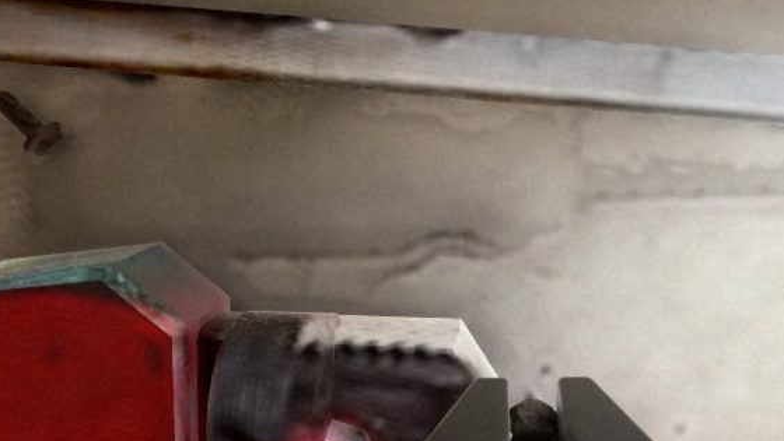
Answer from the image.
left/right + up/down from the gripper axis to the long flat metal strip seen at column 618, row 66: right: 18mm / up: 33mm
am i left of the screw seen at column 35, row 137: nope
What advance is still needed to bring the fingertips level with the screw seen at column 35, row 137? roughly 46mm
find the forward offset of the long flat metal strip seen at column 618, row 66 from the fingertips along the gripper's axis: roughly 54mm
